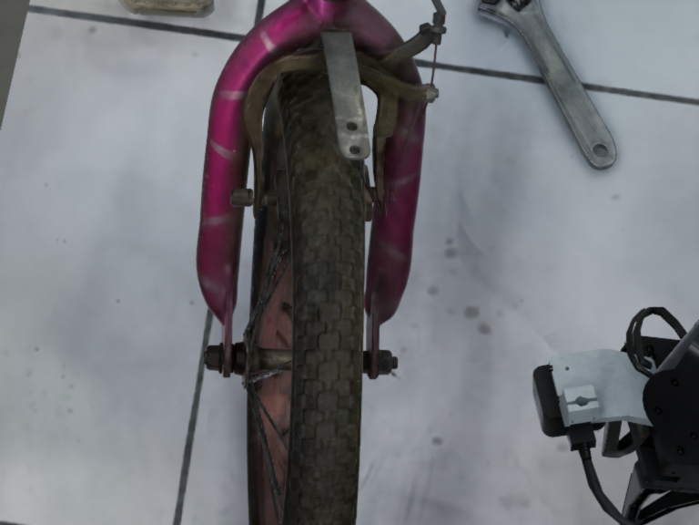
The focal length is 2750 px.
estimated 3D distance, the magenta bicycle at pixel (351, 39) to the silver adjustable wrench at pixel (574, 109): 46 cm
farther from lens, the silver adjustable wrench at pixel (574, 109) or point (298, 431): The silver adjustable wrench at pixel (574, 109)
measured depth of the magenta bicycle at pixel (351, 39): 164 cm
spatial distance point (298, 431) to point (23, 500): 40 cm
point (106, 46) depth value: 208 cm
